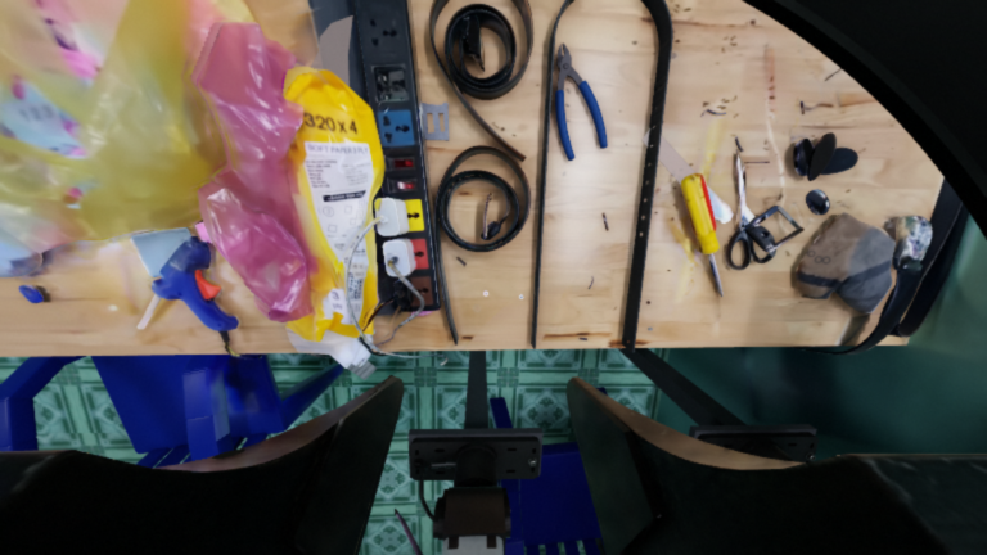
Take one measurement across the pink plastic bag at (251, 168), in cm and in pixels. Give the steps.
Physical size ≈ 27.8 cm
Endpoints: (242, 22), (260, 313)
Size in the image = √((260 − 242)² + (313 − 22)²) = 292 px
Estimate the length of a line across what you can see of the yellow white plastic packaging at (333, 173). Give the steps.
Physical size ≈ 34.6 cm
Endpoints: (332, 22), (336, 359)
Size in the image = √((336 − 332)² + (359 − 22)²) = 337 px
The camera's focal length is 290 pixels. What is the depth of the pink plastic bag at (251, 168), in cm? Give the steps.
Depth = focal length × physical size ÷ size in the image = 290 × 27.8 ÷ 292 = 27.6 cm
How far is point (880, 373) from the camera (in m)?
0.508
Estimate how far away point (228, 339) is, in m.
0.405
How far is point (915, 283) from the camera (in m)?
0.411
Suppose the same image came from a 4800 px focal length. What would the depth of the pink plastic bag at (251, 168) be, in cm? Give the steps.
Depth = focal length × physical size ÷ size in the image = 4800 × 27.8 ÷ 292 = 457.0 cm
